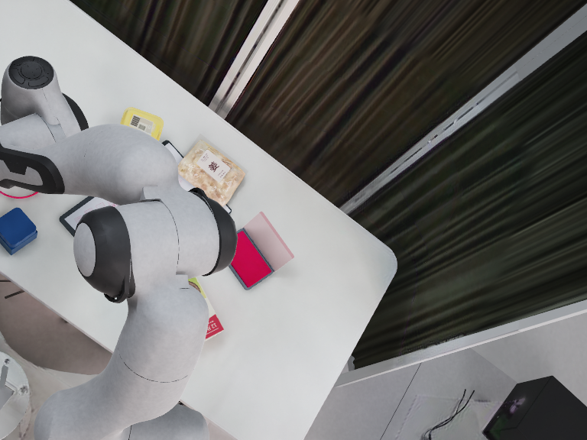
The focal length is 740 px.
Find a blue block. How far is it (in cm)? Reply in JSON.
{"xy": [21, 230], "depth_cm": 143.7}
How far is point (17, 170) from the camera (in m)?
1.102
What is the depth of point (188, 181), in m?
1.662
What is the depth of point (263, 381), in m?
1.581
